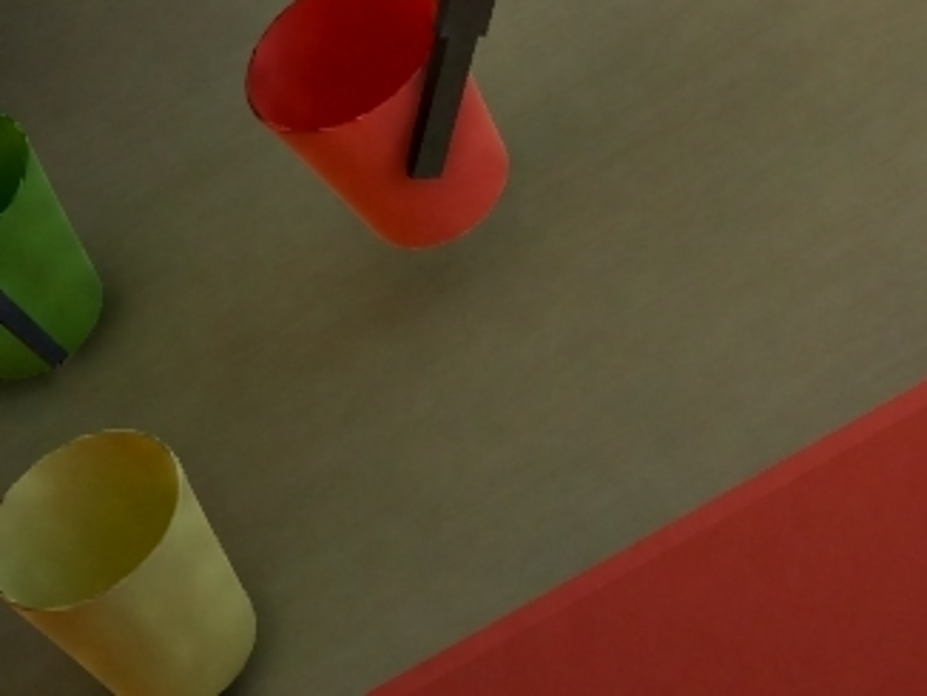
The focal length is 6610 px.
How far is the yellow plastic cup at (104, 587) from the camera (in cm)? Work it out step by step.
Real span ≈ 7.0 cm
Opposite edges: (32, 624), (213, 532)
Span in pixels = √((213 - 32)² + (624 - 532)²) = 203 px
Distance from the camera = focal length × real span / span in pixels = 6610 × 7.0 / 203 = 227.9 cm
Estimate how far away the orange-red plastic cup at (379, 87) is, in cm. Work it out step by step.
Real span ≈ 10.2 cm
Opposite edges: (293, 1), (494, 203)
Span in pixels = √((494 - 293)² + (203 - 1)²) = 285 px
Distance from the camera = focal length × real span / span in pixels = 6610 × 10.2 / 285 = 236.6 cm
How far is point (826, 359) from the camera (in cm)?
230.3
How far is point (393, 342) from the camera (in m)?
2.393
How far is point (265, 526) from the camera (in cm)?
235.5
